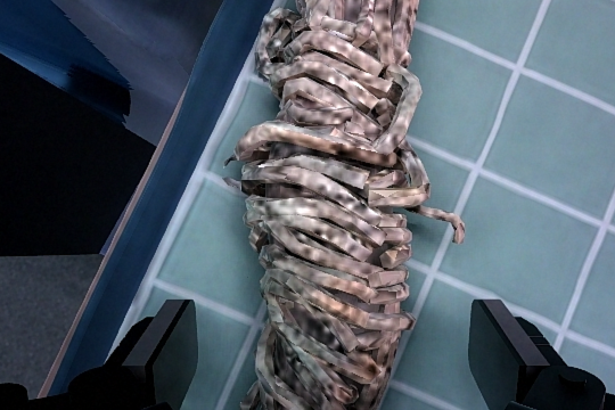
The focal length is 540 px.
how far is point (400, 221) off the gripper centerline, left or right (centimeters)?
right: 1.9cm
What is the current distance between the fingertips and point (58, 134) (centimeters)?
35.4cm
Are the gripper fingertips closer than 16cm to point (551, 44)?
yes
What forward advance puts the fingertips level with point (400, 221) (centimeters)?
0.9cm
